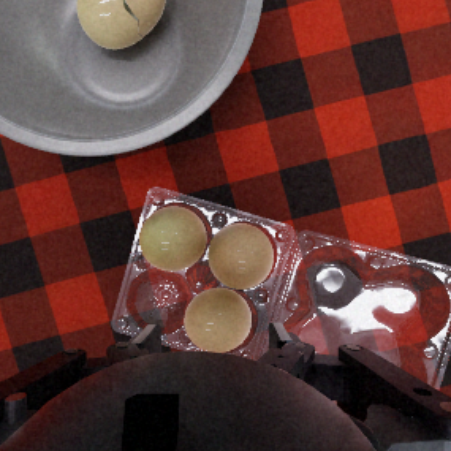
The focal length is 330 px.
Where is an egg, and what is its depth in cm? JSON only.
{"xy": [204, 322], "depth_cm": 19.8}
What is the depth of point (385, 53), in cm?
25.8
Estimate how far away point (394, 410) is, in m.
0.093
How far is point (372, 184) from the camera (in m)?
0.261
